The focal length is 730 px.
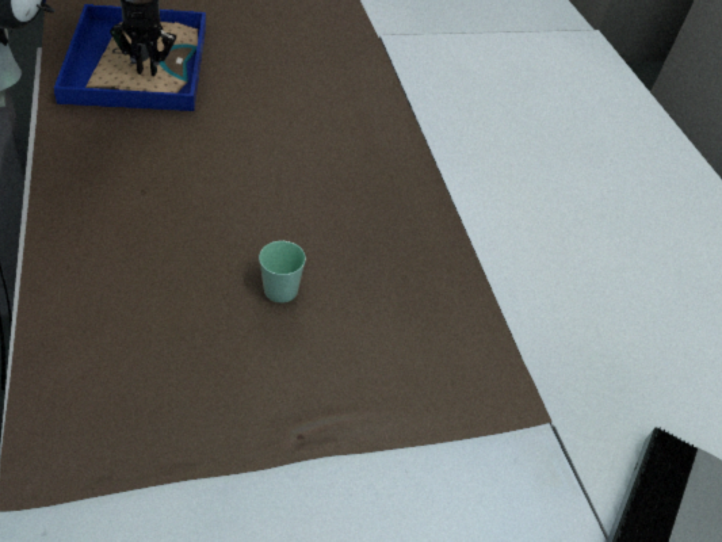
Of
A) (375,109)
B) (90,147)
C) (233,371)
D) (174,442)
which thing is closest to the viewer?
(174,442)

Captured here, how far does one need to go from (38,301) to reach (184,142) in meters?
0.475

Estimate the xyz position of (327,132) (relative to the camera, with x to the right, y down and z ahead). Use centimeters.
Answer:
(-7.3, -30.1, 158.9)

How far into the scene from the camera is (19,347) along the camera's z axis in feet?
3.699

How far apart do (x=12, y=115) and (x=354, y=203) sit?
3.202 feet

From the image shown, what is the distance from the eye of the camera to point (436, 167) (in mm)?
1540

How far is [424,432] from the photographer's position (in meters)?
1.113

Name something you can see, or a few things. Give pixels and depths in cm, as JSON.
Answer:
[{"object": "box", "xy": [77, 77], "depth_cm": 160.9}, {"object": "green cup", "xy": [287, 259], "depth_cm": 125.5}]

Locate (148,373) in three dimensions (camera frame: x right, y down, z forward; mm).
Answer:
(-328, 158, 1124)

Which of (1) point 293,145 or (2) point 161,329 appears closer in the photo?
(2) point 161,329

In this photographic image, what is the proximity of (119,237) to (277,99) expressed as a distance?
53.0cm

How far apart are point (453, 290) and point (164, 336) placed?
506 mm

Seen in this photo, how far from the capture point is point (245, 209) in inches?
54.96

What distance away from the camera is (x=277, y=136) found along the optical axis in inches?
61.37

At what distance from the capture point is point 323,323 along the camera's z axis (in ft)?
4.043

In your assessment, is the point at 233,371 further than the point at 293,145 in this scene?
No

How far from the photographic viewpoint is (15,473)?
99.1 centimetres

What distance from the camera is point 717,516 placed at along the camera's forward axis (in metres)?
1.028
